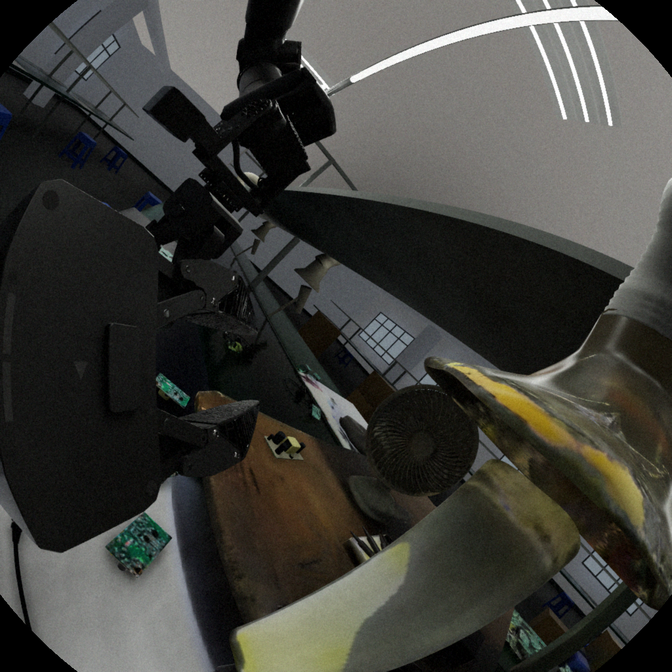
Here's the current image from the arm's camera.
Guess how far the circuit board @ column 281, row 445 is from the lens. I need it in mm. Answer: 322
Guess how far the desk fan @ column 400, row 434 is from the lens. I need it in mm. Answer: 395
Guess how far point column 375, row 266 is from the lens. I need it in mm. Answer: 870
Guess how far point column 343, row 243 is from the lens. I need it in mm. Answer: 952
